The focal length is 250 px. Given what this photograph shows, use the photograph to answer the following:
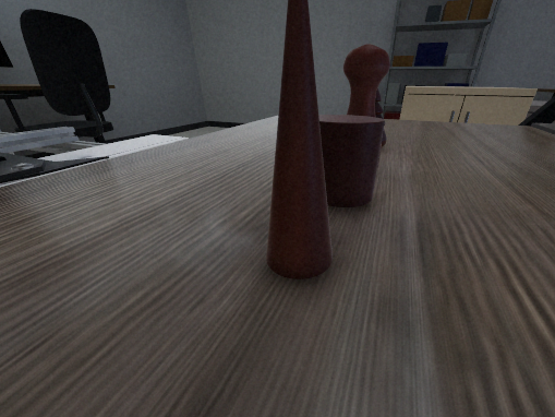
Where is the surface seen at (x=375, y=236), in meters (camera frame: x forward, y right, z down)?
(0.098, 0.042, 0.012)

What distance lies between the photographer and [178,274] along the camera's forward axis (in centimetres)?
8.5

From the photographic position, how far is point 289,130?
64 mm

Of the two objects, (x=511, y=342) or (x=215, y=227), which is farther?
(x=215, y=227)

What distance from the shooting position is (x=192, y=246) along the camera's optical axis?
100 millimetres

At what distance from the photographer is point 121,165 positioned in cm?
20.5

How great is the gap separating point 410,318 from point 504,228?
0.077 metres

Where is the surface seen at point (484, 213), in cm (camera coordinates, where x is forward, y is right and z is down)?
(11.0, 10.4, 0.3)

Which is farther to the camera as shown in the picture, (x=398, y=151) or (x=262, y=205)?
(x=398, y=151)

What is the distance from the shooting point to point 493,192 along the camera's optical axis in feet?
0.432

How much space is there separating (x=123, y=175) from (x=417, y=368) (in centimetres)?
19.7

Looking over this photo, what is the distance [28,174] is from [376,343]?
269 millimetres

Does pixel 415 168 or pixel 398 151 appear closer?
pixel 415 168

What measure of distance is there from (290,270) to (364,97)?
0.130 m

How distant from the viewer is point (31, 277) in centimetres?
8.9

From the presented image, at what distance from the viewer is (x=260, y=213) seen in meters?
0.122

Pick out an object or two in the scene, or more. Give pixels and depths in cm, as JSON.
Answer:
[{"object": "slender reddish-brown cone", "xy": [305, 227], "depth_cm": 7.2}]

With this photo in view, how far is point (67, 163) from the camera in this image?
9.48 inches
